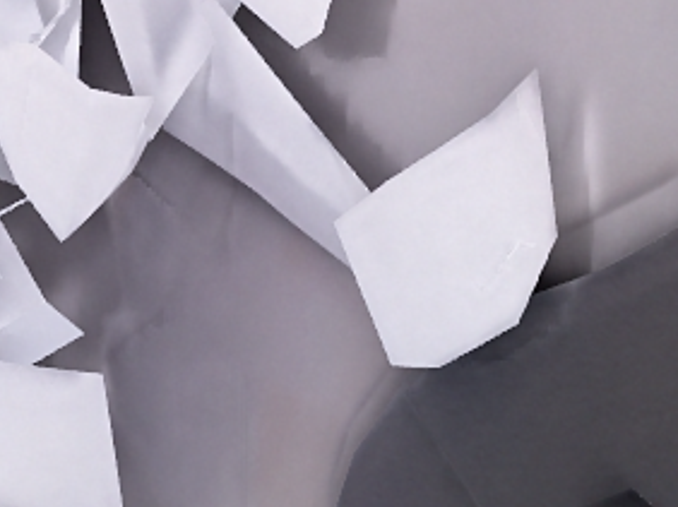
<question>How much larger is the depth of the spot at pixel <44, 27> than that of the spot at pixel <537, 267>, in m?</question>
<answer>About 0.046 metres</answer>
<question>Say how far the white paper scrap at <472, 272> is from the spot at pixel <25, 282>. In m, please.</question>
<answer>About 0.167 metres</answer>
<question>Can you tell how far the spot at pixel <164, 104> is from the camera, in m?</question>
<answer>About 0.313 metres</answer>
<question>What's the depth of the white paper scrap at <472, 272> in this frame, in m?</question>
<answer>About 0.274 metres</answer>
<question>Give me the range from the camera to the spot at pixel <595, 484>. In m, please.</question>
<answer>About 0.294 metres</answer>
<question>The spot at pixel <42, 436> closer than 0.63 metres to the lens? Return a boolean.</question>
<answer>True</answer>
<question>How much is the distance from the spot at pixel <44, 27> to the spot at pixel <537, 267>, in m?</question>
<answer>About 0.237 metres</answer>
